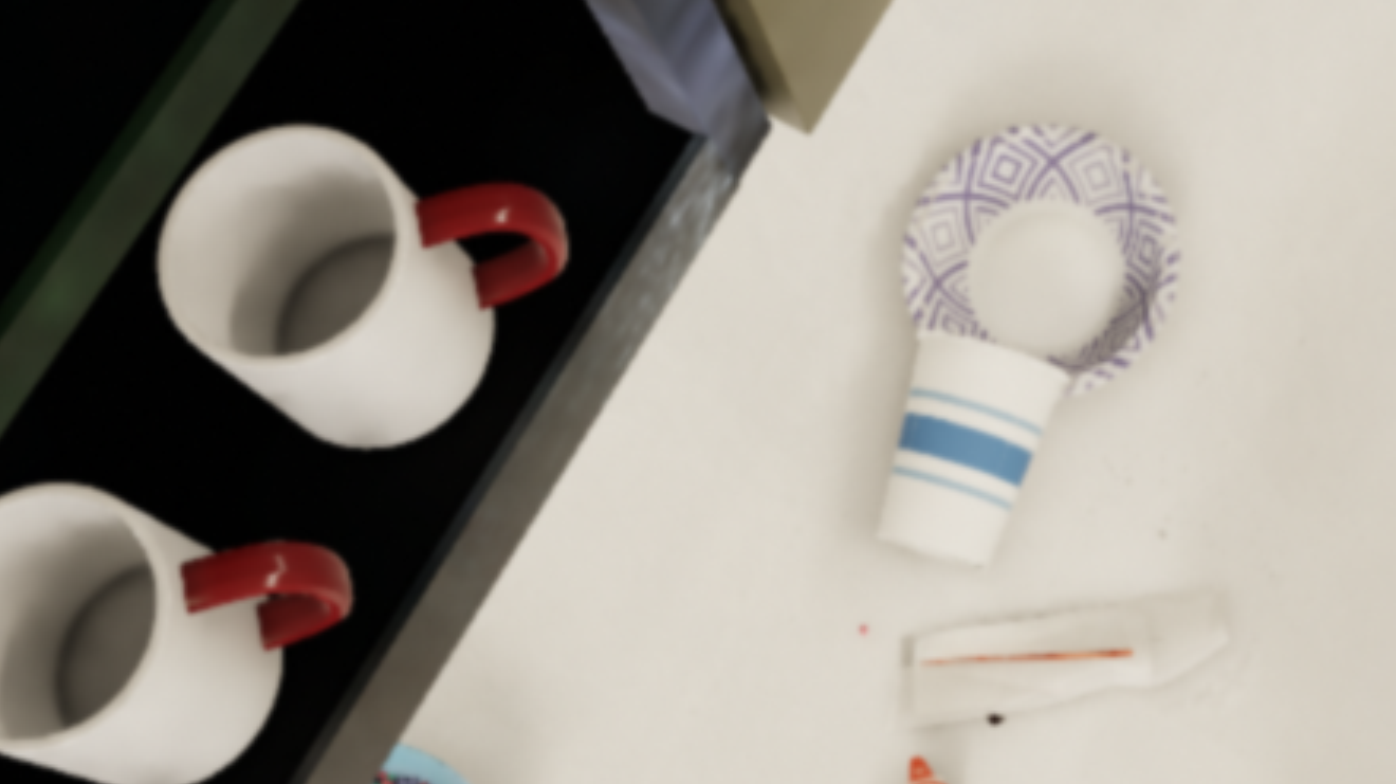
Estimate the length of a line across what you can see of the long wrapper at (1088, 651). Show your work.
Real size ≈ 18.2 cm
Edge pixels: (895, 684), (1223, 629)
Apparent size = √((1223 - 895)² + (684 - 629)²) = 333 px
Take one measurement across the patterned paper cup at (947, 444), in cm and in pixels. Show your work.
Real size ≈ 7.3 cm
Edge pixels: (901, 429), (1027, 471)
Apparent size = √((1027 - 901)² + (471 - 429)²) = 133 px
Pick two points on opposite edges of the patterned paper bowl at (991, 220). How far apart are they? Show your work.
Real size ≈ 15.5 cm
Edge pixels: (926, 190), (1167, 310)
Apparent size = √((1167 - 926)² + (310 - 190)²) = 269 px
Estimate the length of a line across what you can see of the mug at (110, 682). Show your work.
Real size ≈ 7.8 cm
Edge pixels: (86, 777), (154, 517)
Apparent size = √((154 - 86)² + (777 - 517)²) = 269 px
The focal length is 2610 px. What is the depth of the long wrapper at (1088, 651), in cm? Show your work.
Distance = focal length · real size / apparent size = 2610 · 18.2 / 333 = 142.6 cm
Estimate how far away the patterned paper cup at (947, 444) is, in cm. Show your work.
Distance = focal length · real size / apparent size = 2610 · 7.3 / 133 = 143.3 cm
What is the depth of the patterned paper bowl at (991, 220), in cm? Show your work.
Distance = focal length · real size / apparent size = 2610 · 15.5 / 269 = 150.4 cm
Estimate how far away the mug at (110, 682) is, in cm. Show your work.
Distance = focal length · real size / apparent size = 2610 · 7.8 / 269 = 75.7 cm
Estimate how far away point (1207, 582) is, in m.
1.440
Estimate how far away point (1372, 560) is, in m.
1.435
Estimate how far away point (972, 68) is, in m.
1.565
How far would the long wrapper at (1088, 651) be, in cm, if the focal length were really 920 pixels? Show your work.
Distance = focal length · real size / apparent size = 920 · 18.2 / 333 = 50.3 cm
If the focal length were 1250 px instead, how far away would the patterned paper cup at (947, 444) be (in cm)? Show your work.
Distance = focal length · real size / apparent size = 1250 · 7.3 / 133 = 68.6 cm
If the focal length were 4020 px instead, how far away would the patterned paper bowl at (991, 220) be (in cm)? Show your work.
Distance = focal length · real size / apparent size = 4020 · 15.5 / 269 = 231.6 cm
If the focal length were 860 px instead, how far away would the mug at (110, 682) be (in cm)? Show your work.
Distance = focal length · real size / apparent size = 860 · 7.8 / 269 = 24.9 cm
